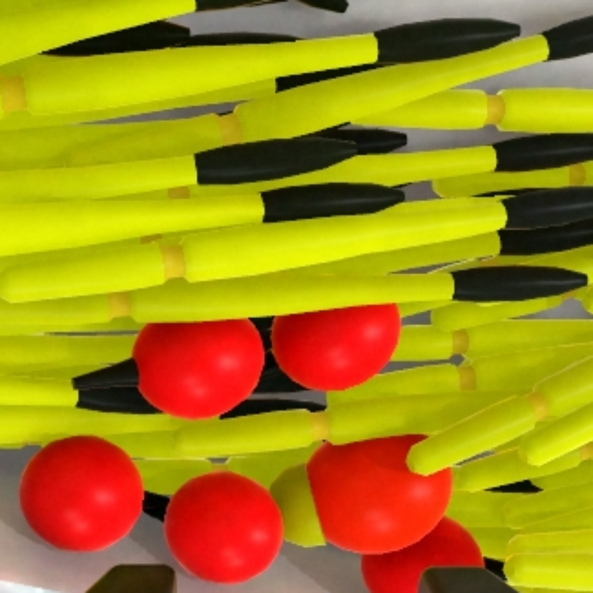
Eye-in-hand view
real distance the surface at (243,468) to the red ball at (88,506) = 2.2 centimetres
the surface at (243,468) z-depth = 12.5 centimetres
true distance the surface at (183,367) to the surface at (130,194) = 1.6 centimetres
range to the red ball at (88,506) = 10.8 centimetres
